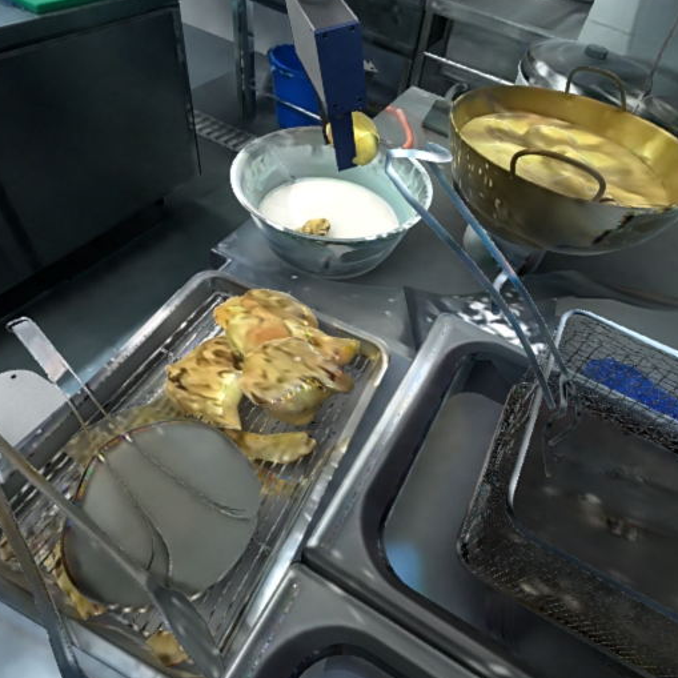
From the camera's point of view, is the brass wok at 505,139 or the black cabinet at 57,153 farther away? the black cabinet
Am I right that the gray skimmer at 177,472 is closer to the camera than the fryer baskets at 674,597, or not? no
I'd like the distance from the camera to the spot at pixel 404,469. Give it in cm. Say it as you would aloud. thirty-seven centimetres
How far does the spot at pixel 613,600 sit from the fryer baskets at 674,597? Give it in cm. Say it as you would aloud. five centimetres
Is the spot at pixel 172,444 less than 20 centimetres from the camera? no
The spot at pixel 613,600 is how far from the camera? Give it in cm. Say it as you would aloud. thirty-two centimetres
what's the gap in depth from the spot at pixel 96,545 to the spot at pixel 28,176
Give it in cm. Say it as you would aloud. ninety-two centimetres
